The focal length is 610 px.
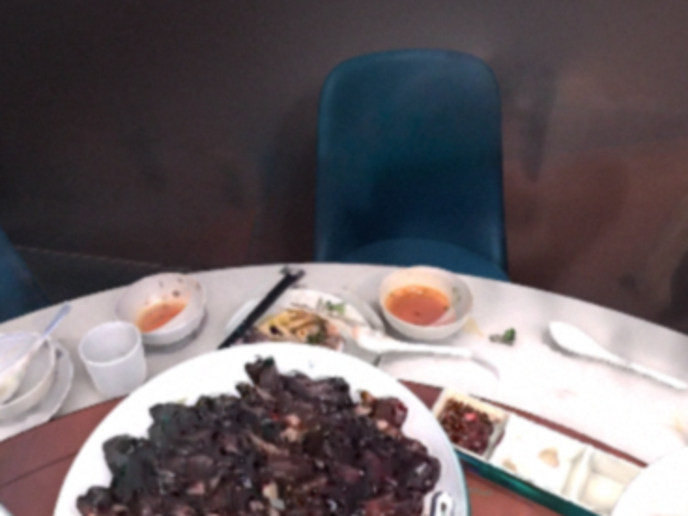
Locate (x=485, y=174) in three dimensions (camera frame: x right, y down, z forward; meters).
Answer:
(0.320, -0.190, 1.422)

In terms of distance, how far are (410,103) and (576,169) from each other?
1.498 feet

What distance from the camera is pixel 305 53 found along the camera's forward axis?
4.975 feet

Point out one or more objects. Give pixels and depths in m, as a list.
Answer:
- white ceramic spoon (559, 333): 0.793 m
- big dish (219, 363): 0.649 m
- white bowl (421, 303): 0.831 m
- white cup (109, 348): 0.744 m
- divided condiment tray (599, 485): 0.579 m

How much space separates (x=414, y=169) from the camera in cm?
151.7

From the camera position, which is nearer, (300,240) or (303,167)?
(303,167)

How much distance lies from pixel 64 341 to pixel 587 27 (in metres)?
1.23

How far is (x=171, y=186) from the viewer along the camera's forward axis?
185.5 centimetres

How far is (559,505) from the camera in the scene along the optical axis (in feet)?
1.81

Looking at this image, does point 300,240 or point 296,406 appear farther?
point 300,240

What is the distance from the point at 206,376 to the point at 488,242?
0.97 metres

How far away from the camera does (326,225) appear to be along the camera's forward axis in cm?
142.2

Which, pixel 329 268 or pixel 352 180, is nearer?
pixel 329 268

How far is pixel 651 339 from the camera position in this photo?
0.81m

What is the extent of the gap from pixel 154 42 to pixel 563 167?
110.4cm

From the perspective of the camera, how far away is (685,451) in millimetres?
488

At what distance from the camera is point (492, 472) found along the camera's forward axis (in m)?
0.57

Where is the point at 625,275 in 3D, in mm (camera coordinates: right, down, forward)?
(753, 47, 1712)
